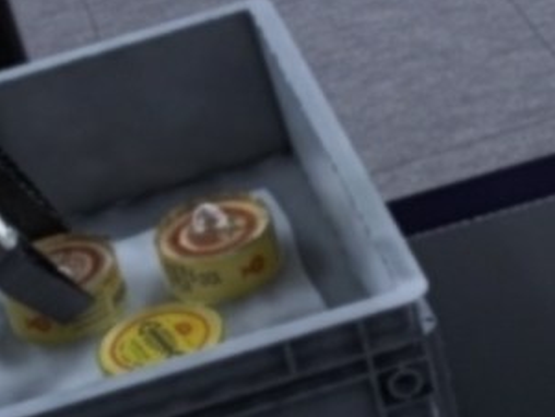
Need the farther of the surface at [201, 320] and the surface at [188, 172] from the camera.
surface at [188, 172]
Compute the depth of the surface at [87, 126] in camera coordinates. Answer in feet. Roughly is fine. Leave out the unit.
5
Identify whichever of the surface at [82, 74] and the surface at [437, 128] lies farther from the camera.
surface at [437, 128]
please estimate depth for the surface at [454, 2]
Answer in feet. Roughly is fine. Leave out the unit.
11
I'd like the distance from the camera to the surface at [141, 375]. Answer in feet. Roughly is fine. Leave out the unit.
3
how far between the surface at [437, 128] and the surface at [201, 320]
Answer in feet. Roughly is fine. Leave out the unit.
6
